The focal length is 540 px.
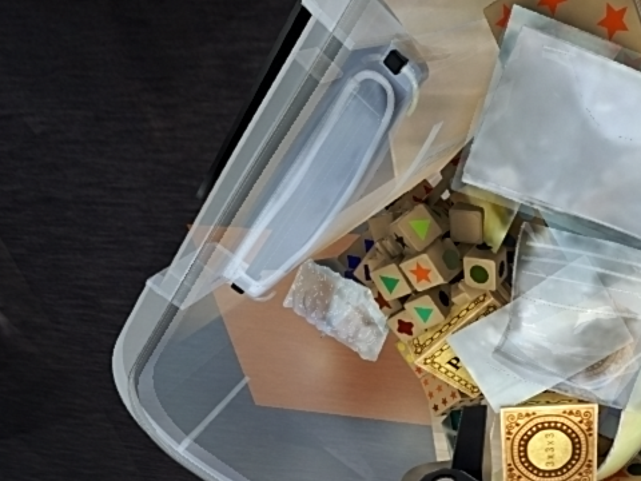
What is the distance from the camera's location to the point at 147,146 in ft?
5.25

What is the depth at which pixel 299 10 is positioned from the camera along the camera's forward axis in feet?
0.71

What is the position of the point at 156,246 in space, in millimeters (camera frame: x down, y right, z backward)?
(50, -376, -1739)

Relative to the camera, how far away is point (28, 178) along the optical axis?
72.26 inches

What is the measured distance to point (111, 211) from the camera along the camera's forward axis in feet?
5.76

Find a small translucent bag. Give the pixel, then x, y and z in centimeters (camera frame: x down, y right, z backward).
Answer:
(335, 309), at (4.0, 1.3, -30.9)

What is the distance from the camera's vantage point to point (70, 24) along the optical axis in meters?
1.55

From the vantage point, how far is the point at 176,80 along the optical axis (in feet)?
4.85

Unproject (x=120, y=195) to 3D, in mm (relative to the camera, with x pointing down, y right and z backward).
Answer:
(-76, -439, -1714)

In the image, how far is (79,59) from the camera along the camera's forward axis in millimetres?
1582

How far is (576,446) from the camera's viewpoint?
0.897 feet
